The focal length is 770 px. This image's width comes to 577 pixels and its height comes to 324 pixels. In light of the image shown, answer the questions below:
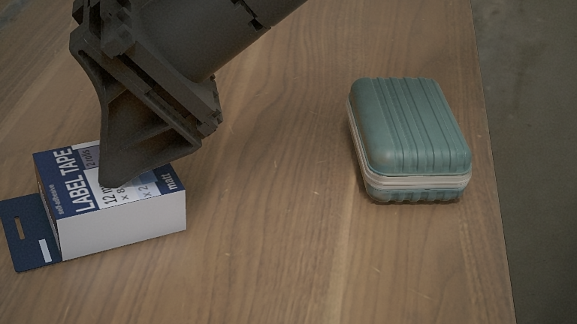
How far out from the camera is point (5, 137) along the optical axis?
613mm

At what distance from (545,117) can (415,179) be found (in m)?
0.78

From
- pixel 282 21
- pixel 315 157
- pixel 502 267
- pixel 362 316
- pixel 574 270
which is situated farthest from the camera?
pixel 574 270

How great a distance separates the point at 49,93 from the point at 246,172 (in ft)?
0.67

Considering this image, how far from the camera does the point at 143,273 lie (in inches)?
19.54

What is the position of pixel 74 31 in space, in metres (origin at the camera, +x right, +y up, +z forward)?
(-0.120, 0.073, 0.430)

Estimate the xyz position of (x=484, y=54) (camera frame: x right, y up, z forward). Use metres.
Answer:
(0.308, 0.169, 1.203)

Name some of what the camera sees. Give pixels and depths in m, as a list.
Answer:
- label tape box (49, 229): 0.523 m

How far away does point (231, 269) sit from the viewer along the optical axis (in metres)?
0.50

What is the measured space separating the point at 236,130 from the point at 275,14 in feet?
0.70

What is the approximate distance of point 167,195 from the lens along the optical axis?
1.664 feet

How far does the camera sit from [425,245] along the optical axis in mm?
531

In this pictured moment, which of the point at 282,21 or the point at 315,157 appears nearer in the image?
the point at 315,157

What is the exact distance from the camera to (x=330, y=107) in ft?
2.21

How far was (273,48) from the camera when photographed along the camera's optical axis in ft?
2.49

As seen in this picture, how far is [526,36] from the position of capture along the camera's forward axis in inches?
46.30

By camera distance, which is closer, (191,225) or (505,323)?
(505,323)

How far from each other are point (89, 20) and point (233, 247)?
0.599ft
